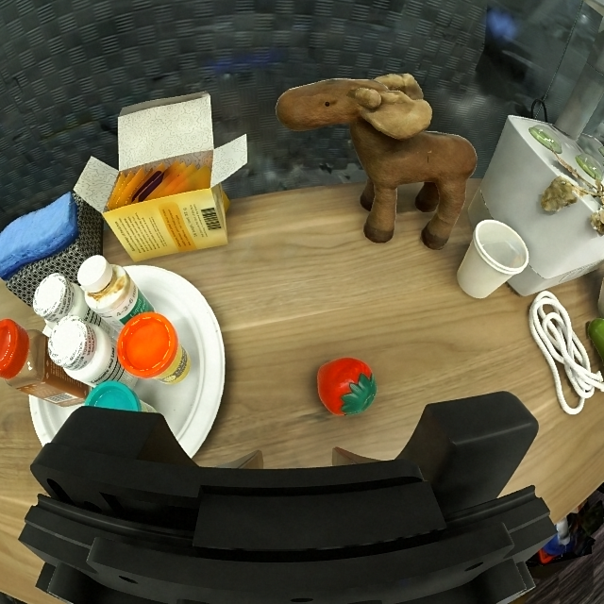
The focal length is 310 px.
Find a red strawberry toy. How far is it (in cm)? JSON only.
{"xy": [339, 393], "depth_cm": 20.6}
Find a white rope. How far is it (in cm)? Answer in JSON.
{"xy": [568, 361], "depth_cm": 23.1}
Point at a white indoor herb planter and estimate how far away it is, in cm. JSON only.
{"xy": [555, 247], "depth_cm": 21.6}
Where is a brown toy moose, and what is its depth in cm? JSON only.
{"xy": [373, 104], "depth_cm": 18.7}
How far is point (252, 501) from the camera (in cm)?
3.1
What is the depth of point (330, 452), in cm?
22.2
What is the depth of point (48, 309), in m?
0.18
